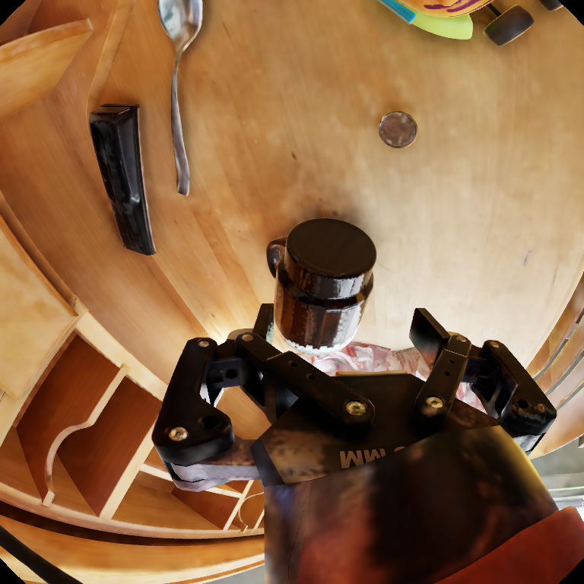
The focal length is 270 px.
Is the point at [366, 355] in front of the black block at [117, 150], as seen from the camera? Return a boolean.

False

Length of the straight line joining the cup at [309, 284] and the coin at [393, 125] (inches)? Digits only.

4.3

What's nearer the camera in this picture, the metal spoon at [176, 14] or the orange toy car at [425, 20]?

orange toy car

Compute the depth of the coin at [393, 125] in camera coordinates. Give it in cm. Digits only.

13.0

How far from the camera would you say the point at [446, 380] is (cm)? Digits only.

8.0

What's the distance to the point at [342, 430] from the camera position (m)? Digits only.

0.069

